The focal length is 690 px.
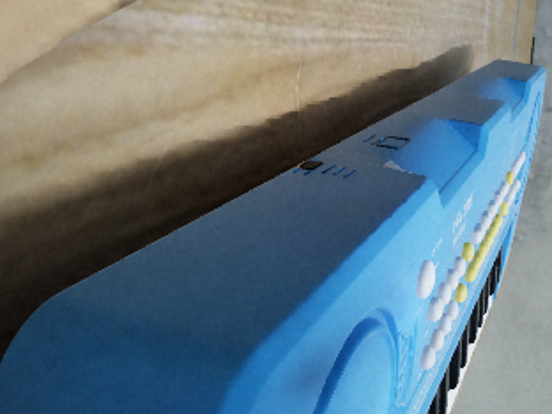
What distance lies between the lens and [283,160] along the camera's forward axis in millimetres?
201

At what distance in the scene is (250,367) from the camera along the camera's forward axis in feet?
0.268

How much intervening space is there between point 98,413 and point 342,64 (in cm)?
17.8

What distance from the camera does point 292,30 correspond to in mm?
199

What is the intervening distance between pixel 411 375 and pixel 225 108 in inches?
3.15

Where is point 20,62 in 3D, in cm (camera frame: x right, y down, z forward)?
(-3.1, -1.7, 9.2)

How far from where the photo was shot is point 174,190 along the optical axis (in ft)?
0.494

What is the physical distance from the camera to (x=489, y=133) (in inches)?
9.07

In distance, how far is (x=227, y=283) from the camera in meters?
0.101

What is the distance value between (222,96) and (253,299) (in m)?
0.080

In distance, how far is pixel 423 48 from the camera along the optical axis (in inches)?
13.61

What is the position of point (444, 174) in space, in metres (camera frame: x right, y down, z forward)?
(0.048, -0.009, 0.192)

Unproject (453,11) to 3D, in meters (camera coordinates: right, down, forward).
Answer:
(0.104, -0.113, 0.406)

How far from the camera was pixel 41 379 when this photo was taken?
85 mm

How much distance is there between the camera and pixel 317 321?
0.316ft

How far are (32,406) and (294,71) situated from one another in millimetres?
138
